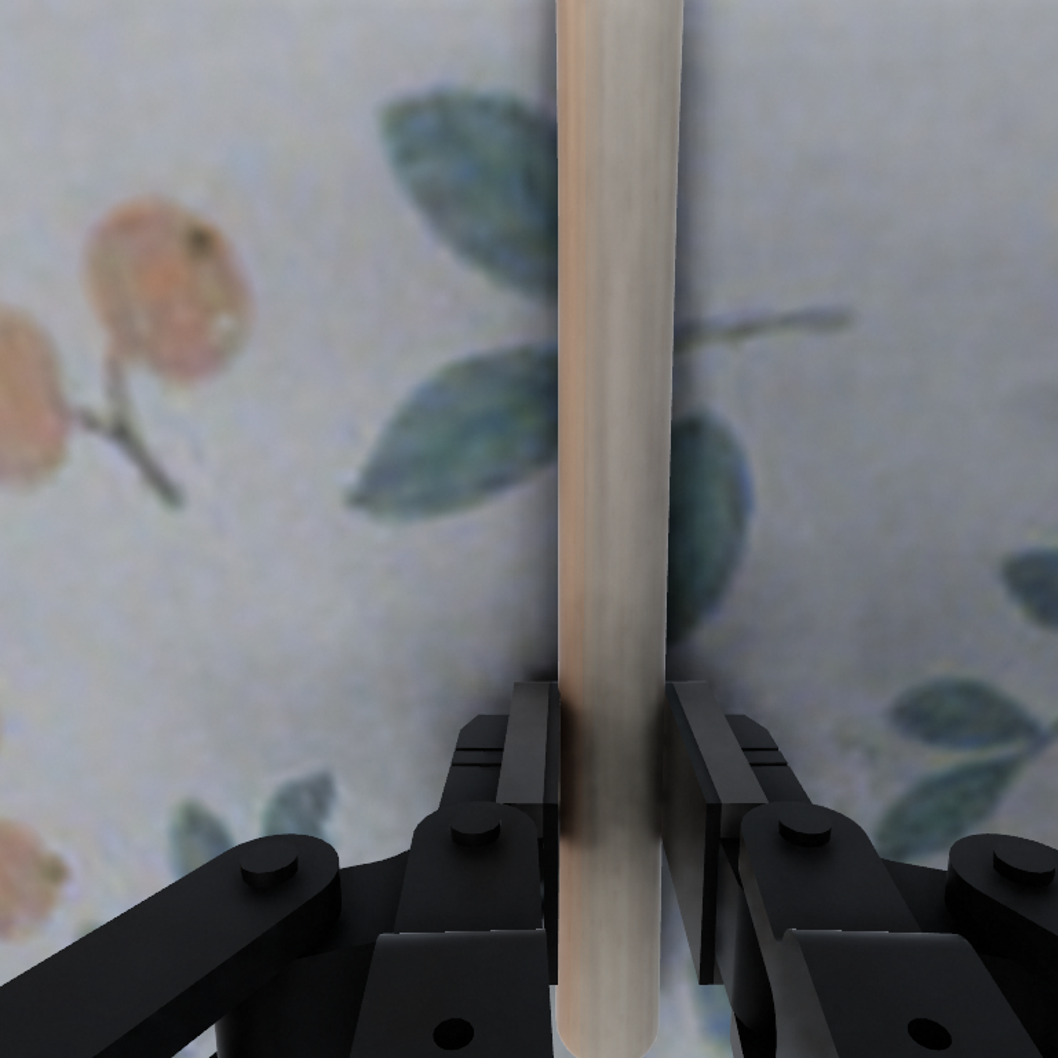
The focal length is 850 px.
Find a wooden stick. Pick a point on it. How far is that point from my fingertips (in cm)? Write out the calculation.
Where the fingertips would meet: at (611, 764), depth: about 12.1 cm
Wooden stick: at (610, 547), depth: about 10.8 cm
Ahead = object depth - fingertip depth = 10.8 - 12.1 = -1.3 cm
Right of the fingertips: about -0.1 cm
Down from the fingertips: about -3.1 cm
Distance = sqrt(ahead^2 + right^2 + down^2) = sqrt((-1.3)^2 + (-0.1)^2 + (-3.1)^2) = 3.4 cm
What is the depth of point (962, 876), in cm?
7.5
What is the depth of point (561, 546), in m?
0.114
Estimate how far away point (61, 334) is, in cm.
11.9
